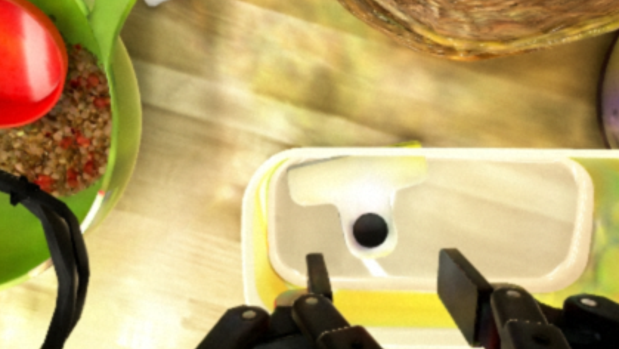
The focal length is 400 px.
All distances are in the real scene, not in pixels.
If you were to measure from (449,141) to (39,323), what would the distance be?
332mm

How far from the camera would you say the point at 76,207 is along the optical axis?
0.836 feet

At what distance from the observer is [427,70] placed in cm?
26.8

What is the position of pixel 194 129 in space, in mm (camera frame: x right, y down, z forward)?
(-79, -30, 272)

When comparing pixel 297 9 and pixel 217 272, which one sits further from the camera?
pixel 217 272

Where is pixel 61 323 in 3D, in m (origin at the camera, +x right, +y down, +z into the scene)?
(-0.070, 0.042, 0.109)

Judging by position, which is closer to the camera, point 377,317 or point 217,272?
point 377,317

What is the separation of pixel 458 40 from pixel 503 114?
109 millimetres

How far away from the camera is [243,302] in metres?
0.294

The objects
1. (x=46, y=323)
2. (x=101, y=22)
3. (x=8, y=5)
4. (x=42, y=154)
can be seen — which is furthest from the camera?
(x=46, y=323)

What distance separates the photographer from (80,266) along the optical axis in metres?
0.119

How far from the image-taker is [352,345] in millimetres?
90

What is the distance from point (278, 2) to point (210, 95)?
0.074m

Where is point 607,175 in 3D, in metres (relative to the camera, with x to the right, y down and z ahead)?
(0.188, 0.001, 0.257)

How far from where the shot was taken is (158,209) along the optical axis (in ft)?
0.923

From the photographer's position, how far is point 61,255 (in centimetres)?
11.2

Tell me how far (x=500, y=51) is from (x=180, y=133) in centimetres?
19.7

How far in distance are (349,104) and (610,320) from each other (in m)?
0.193

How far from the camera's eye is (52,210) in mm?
114

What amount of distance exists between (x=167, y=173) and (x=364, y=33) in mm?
162

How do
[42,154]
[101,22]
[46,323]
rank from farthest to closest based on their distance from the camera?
1. [46,323]
2. [42,154]
3. [101,22]

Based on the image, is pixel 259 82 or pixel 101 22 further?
pixel 259 82

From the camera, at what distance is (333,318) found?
0.108 m
